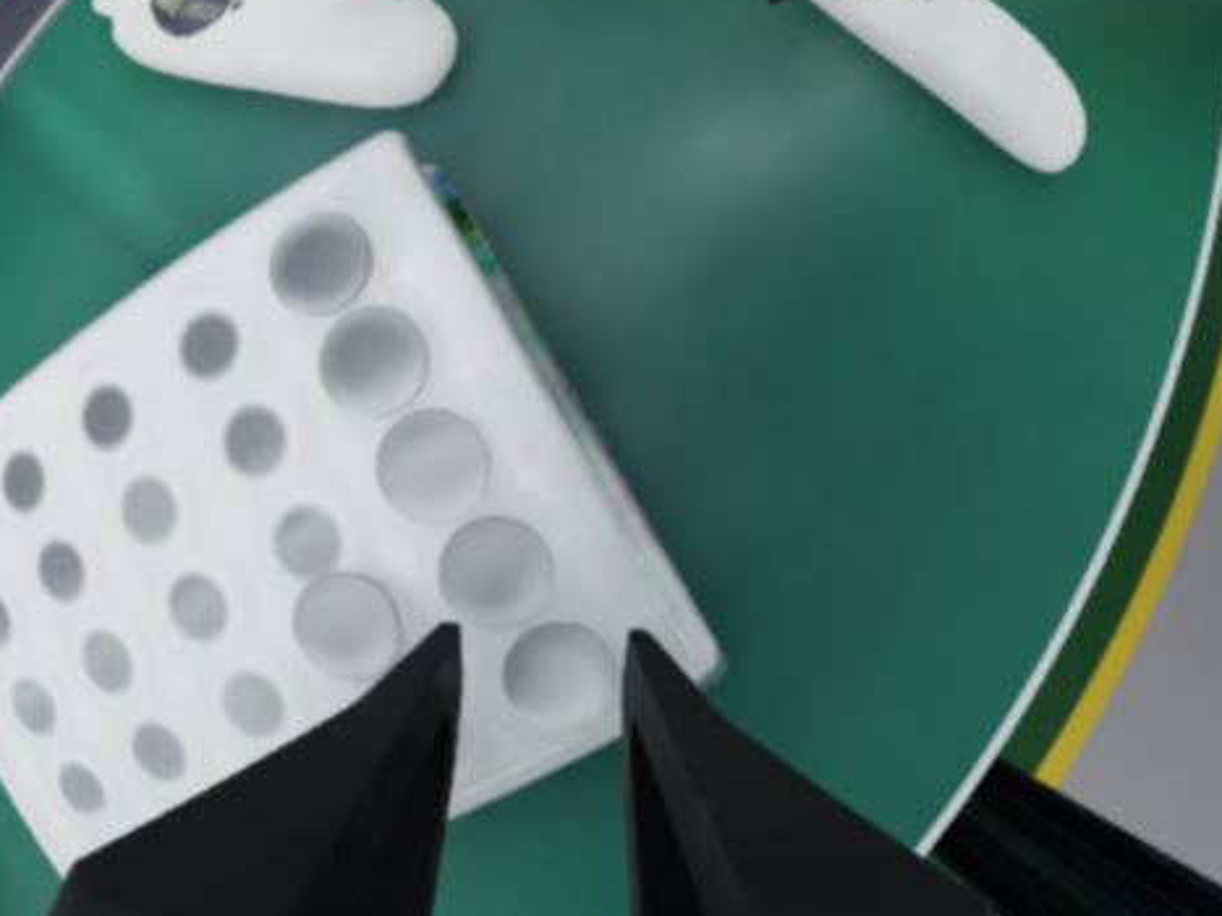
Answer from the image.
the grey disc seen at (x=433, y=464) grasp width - 2.0 centimetres
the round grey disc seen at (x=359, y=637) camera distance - 11.8 centimetres
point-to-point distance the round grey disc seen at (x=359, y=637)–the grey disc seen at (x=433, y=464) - 3.3 centimetres
